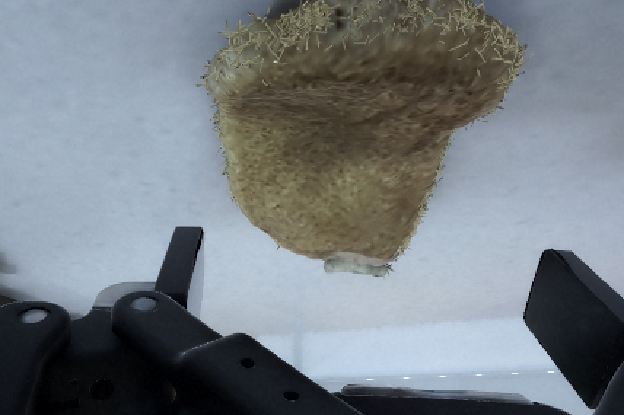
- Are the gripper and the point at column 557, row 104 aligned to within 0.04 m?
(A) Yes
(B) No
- B
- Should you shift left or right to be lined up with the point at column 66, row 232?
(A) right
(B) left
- B
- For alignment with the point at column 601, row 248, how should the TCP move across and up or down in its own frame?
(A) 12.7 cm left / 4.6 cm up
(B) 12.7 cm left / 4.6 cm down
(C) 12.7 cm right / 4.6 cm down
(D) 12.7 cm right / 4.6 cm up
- C
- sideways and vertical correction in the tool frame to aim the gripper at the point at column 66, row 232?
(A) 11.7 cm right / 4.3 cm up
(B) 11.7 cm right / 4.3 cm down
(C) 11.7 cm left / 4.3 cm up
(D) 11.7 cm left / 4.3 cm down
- D
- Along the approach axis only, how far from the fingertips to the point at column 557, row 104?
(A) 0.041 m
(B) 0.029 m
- B
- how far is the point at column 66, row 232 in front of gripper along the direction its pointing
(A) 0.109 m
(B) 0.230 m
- A
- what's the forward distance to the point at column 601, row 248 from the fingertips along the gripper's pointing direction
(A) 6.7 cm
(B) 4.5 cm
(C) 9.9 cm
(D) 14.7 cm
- C
